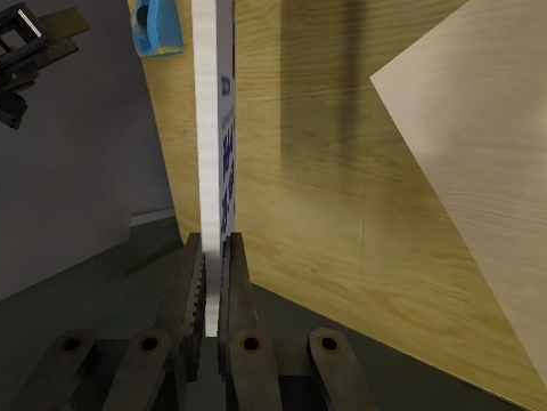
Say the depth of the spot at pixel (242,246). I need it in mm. Approx. 131 millimetres.
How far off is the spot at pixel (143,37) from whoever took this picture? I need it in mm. Approx. 399 millimetres.
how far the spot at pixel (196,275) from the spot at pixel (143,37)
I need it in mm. Approx. 398 millimetres.
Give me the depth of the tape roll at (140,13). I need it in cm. Approx. 38.1 centimetres.
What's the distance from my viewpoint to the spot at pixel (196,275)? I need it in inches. Approx. 4.5 inches.
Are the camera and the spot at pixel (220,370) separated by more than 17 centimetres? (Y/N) N.
